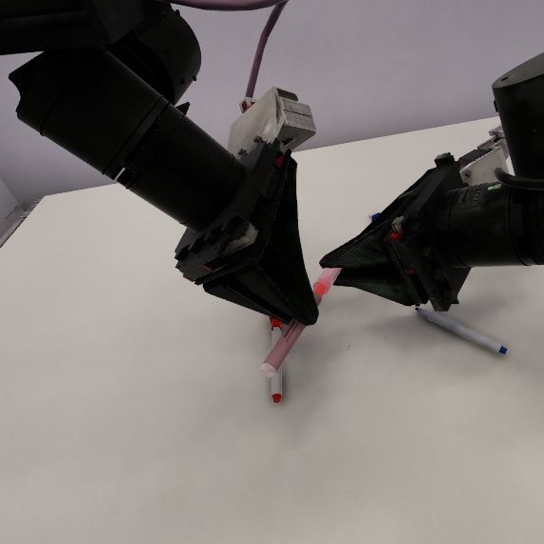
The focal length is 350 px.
**How far does the camera sit from the pink pen located at (x=268, y=371)?**
About 23.0 cm

**Estimate the distance from the camera to the spot at pixel (x=184, y=328).**
About 39.5 cm

**Let me know the depth of the spot at pixel (x=394, y=415).**
About 27.2 cm

